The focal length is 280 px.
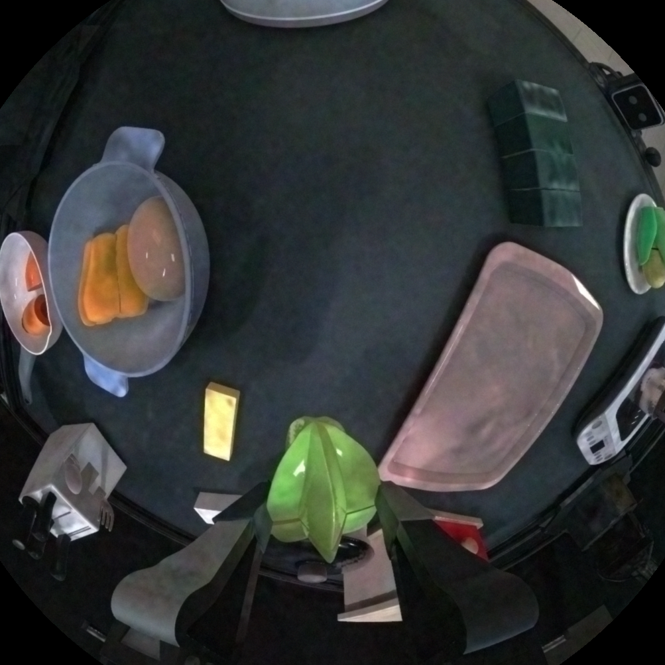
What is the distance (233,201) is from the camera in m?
0.145

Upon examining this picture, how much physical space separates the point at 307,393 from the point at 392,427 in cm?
7.5

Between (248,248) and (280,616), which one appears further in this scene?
(280,616)

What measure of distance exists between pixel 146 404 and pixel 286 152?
23.1 cm

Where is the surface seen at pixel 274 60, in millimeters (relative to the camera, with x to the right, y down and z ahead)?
(-35, -167, 108)

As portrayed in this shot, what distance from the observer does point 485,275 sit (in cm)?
14.8

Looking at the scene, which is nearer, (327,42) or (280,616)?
(327,42)

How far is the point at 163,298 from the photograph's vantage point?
0.129 m

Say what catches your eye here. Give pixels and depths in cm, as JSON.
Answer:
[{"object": "pink rectangular slab", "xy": [535, 363], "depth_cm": 18.3}, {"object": "green toy vegetable", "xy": [313, 490], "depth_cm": 8.1}, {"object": "green sushi slice", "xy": [558, 172], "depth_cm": 9.9}, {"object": "white toy appliance", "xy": [592, 437], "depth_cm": 19.5}]

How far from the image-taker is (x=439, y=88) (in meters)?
0.114

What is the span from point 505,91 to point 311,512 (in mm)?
229

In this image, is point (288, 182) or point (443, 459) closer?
point (288, 182)

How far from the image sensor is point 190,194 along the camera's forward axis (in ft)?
0.465

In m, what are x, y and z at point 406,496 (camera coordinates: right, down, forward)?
(0.027, 0.059, 0.085)

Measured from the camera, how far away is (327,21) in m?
0.091

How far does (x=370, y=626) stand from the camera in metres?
0.310

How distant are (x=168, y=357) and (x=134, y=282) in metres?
0.052

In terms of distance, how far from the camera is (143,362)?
0.139 m
